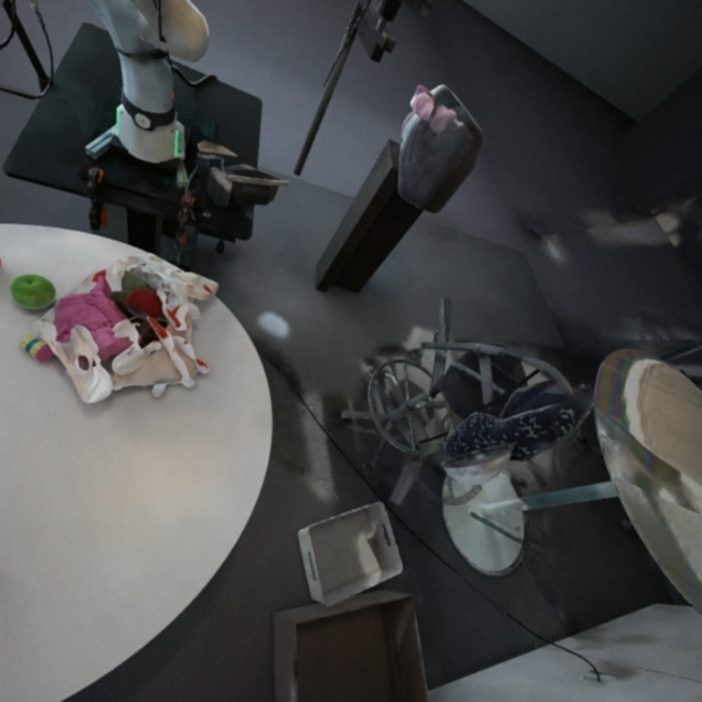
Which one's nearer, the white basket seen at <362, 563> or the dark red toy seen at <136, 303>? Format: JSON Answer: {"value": "dark red toy"}
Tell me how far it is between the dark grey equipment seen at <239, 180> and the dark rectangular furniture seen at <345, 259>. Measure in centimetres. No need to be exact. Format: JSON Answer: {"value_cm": 101}
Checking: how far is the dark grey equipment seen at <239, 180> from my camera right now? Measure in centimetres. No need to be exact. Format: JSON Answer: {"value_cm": 108}
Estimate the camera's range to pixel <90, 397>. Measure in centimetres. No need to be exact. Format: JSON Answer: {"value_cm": 74}
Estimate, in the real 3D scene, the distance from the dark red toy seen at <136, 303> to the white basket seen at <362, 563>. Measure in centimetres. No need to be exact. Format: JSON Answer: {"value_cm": 146}
